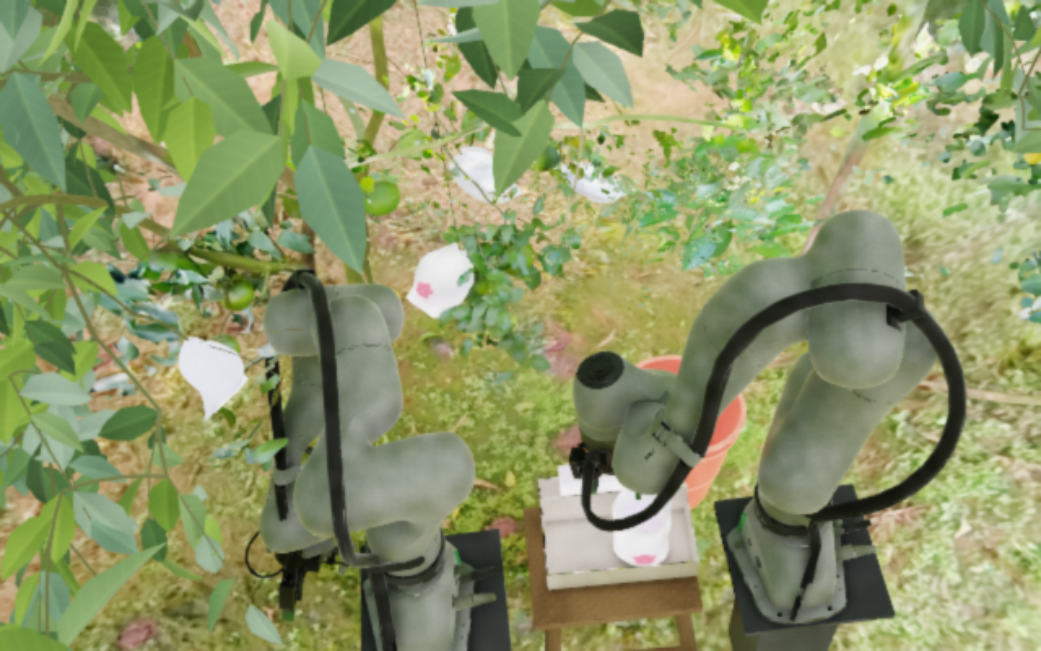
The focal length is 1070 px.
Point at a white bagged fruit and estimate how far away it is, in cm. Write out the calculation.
Position in the image: (204, 363)
Edge pixels: (190, 382), (240, 357)
Size in the image = √((240 − 190)² + (382 − 357)²) = 56 px
Actual size ≈ 8.1 cm
Distance from the camera = focal length × actual size / size in the image = 1070 × 8.1 / 56 = 154.8 cm
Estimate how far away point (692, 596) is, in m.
1.88
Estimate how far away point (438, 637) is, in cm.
167.4
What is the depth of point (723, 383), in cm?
127.7
